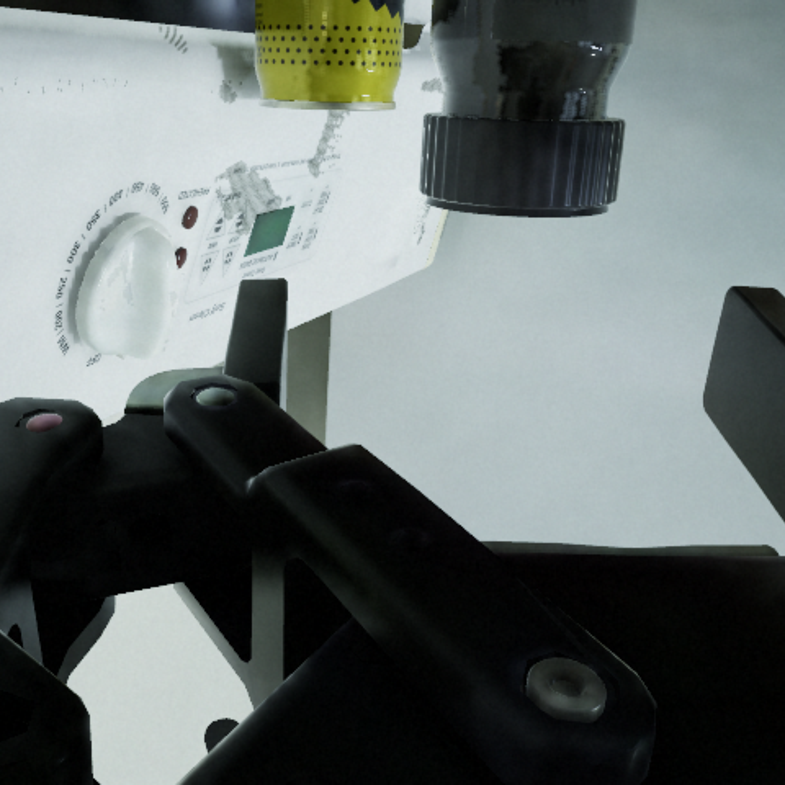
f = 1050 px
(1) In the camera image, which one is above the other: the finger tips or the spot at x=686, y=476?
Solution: the finger tips
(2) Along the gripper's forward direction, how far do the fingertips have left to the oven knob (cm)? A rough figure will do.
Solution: ~19 cm
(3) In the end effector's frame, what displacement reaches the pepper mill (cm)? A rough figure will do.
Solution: right: 1 cm, up: 3 cm and forward: 3 cm
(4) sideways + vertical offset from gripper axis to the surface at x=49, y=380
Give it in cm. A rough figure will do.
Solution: left: 12 cm and down: 10 cm
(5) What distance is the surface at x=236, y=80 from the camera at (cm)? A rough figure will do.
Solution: ~40 cm
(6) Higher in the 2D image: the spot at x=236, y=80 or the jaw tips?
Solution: the spot at x=236, y=80
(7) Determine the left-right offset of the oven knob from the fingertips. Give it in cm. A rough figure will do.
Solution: left: 9 cm
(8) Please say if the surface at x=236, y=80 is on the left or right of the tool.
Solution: left
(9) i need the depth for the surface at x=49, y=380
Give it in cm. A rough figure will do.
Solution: ~38 cm
